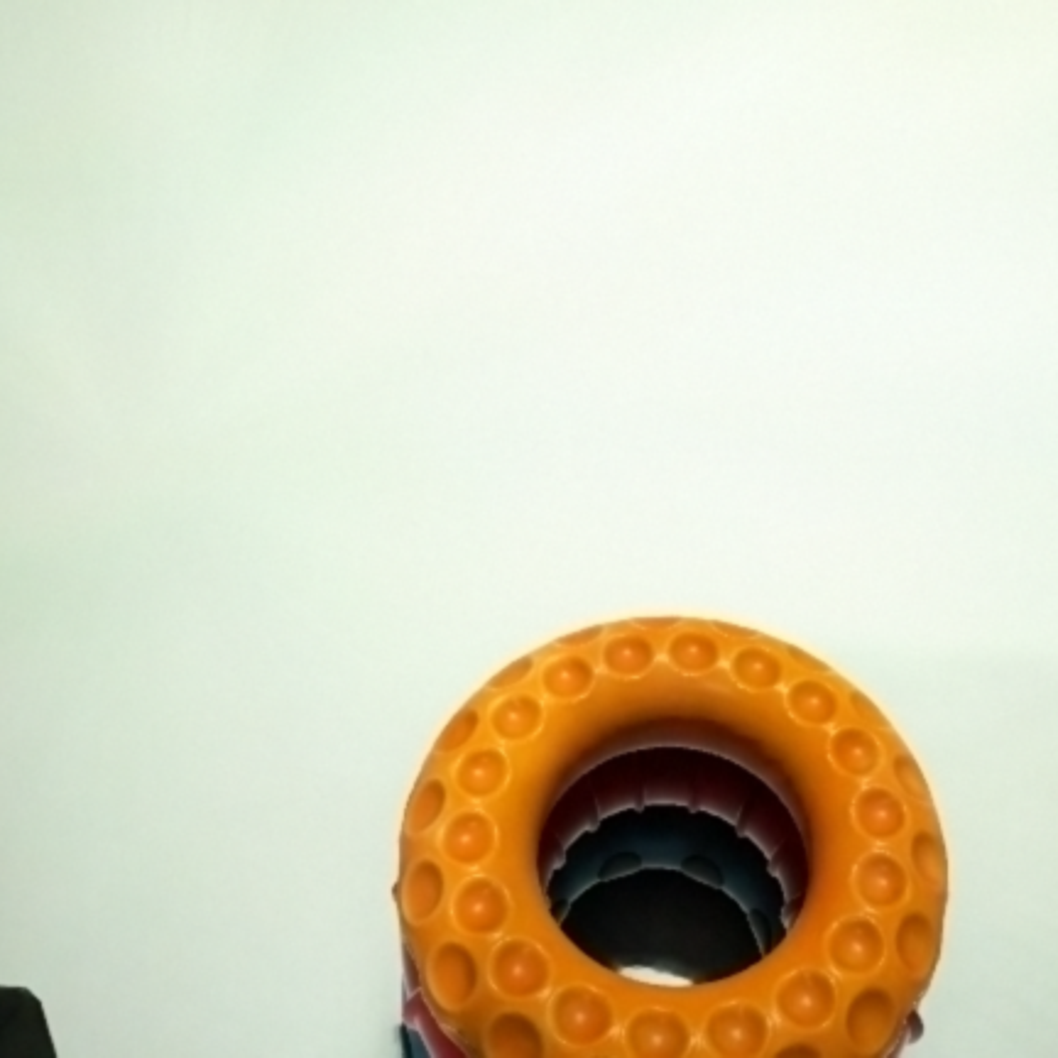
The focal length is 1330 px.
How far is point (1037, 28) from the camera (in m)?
0.490
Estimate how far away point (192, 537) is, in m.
0.333
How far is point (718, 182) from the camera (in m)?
0.428
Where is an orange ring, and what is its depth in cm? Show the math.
Location: (657, 691)
Endpoints: (399, 836), (942, 836)
Apparent size = 942 - 399 = 543 px
True size ≈ 8.6 cm
Depth = focal length · true size / apparent size = 1330 · 8.6 / 543 = 21.1 cm
